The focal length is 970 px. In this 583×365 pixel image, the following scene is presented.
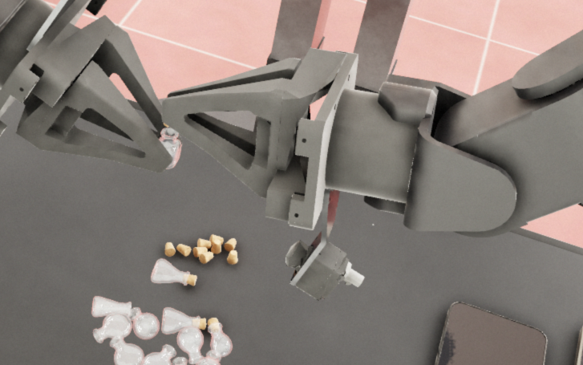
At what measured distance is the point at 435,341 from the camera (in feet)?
2.317

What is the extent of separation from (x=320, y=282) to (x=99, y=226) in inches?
8.80

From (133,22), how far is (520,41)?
0.945m

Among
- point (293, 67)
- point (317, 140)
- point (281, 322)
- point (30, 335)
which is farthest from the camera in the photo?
point (281, 322)

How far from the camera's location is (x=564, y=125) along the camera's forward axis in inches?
18.82

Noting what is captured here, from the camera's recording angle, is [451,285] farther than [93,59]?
Yes

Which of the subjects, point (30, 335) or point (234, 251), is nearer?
point (30, 335)

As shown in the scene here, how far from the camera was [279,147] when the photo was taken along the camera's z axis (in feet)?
1.719

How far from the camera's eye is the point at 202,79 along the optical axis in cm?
207.0

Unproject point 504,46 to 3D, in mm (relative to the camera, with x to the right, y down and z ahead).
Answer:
(518, -331, 2376)

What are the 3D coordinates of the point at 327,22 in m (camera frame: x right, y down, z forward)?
(0.086, -0.383, 2.319)

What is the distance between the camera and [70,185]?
0.756 meters

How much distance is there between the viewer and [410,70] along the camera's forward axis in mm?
2231

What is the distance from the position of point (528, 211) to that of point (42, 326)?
1.107 feet

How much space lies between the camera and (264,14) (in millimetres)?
2295

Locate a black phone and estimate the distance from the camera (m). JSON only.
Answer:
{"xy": [487, 344], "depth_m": 0.702}

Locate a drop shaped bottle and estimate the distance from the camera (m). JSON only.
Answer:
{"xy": [224, 342], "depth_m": 0.654}

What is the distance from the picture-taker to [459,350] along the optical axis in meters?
0.694

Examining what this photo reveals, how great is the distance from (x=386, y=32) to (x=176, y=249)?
0.460 m
